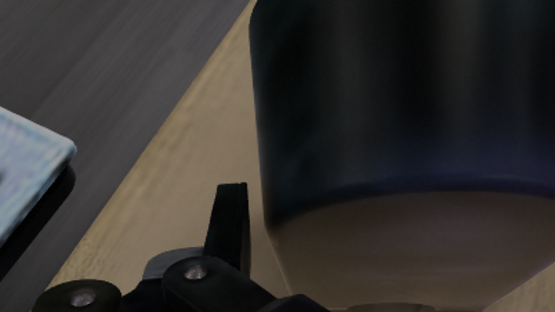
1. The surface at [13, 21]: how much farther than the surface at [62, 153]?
108.9 cm.
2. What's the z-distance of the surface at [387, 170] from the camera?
12.4 cm.
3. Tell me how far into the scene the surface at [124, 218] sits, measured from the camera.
29.8 cm.
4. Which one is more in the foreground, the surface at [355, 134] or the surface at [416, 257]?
The surface at [355, 134].
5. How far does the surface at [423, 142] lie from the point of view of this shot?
12.3 cm.
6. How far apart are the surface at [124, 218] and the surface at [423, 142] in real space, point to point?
20.3 cm.
